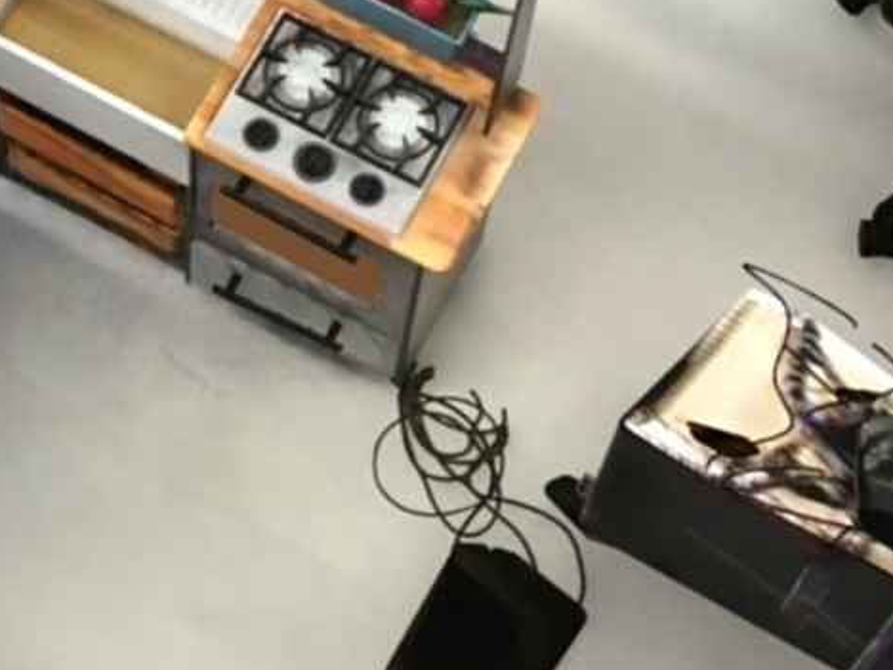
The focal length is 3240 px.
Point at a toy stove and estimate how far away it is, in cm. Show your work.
Position in the image: (388, 144)
Edge pixels: (241, 72), (438, 174)
Size in pixels = √((438 − 241)² + (174 − 72)²) = 222 px
Physical size ≈ 29.7 cm
Distance from the camera = focal length × physical size / size in pixels = 3240 × 29.7 / 222 = 433.5 cm
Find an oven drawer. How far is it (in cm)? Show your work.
Position in the image: (237, 287)
Edge pixels: (190, 259), (396, 361)
Size in pixels = √((396 − 190)² + (361 − 259)²) = 230 px
Physical size ≈ 33.3 cm
Distance from the camera = focal length × physical size / size in pixels = 3240 × 33.3 / 230 = 469.1 cm
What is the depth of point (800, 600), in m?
4.207
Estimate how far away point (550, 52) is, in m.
5.009
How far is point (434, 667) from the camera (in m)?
4.578
